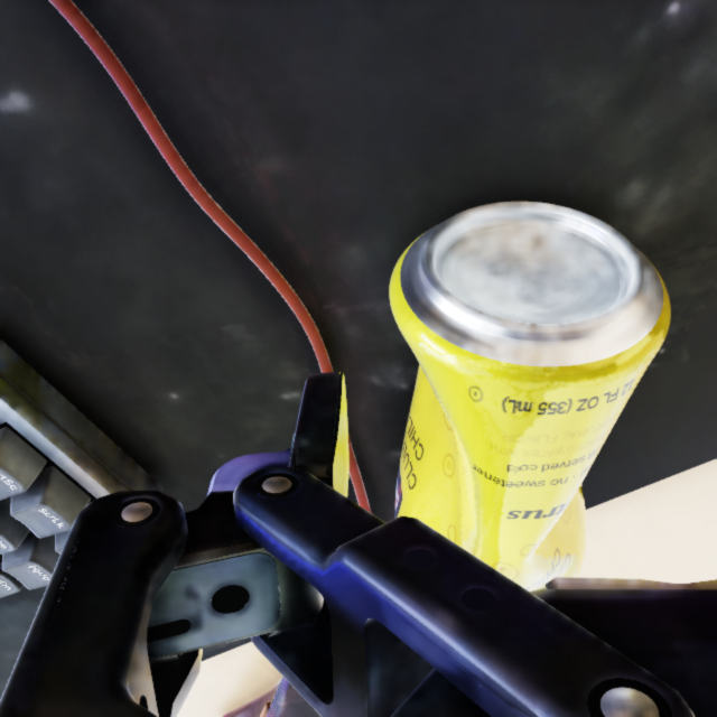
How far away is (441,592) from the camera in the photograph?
3.42 inches

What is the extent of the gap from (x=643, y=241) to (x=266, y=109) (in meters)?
0.111

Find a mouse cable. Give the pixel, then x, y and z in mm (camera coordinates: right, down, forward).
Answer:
(243, 241), at (-31, -31, 223)

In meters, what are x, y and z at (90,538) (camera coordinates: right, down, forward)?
(-0.034, 0.023, 0.105)

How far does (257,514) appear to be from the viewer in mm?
110

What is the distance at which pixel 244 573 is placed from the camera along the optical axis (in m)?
0.112

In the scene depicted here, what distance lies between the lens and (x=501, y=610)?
84 millimetres

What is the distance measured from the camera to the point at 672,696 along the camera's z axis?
0.073 meters

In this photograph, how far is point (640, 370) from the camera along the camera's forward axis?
180 millimetres

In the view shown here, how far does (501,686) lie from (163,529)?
0.163 feet

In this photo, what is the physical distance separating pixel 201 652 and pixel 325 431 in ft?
0.124

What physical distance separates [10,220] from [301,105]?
8.8 cm

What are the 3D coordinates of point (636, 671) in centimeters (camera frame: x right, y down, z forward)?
(2.5, 2.9, 7.6)

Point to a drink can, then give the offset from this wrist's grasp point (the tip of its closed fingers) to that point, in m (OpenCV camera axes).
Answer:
(538,381), offset (-0.004, -0.001, 0.002)

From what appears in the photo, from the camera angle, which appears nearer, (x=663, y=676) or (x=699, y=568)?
(x=663, y=676)

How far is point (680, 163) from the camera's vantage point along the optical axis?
0.723ft

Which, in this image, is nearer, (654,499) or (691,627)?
(691,627)

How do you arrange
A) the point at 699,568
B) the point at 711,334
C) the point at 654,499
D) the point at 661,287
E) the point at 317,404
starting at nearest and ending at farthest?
the point at 317,404, the point at 661,287, the point at 711,334, the point at 654,499, the point at 699,568

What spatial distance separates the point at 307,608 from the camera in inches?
4.68
